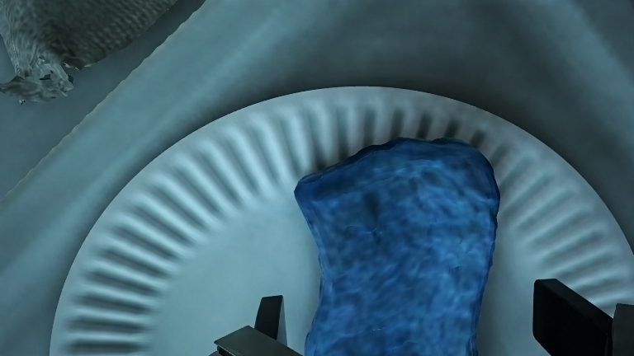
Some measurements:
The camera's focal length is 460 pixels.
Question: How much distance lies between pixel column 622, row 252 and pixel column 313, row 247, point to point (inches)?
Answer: 4

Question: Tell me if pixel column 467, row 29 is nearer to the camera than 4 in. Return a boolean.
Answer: false

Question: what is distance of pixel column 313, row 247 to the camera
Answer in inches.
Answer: 7

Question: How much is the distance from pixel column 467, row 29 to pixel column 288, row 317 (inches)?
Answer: 5

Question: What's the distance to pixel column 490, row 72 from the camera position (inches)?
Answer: 6

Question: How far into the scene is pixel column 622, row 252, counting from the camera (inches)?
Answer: 7

